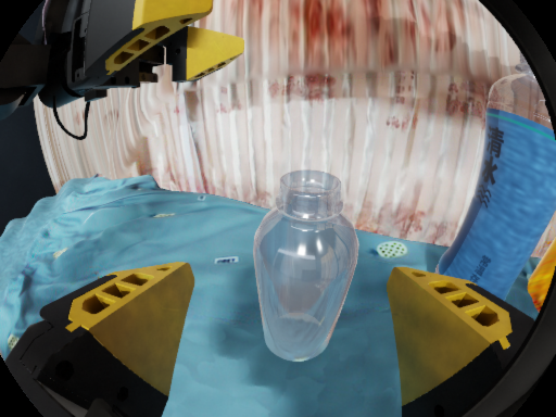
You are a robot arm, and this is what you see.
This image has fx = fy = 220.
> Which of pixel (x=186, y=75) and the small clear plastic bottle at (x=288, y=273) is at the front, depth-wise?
Pretty sure it's the small clear plastic bottle at (x=288, y=273).
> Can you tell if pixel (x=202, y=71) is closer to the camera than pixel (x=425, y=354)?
no
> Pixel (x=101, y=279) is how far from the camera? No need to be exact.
6 cm, roughly.
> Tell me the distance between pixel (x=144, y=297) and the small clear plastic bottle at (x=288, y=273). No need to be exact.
roughly 5 cm
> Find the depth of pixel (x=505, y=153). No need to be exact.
8 cm from the camera.
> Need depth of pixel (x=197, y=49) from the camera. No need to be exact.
Around 16 cm.
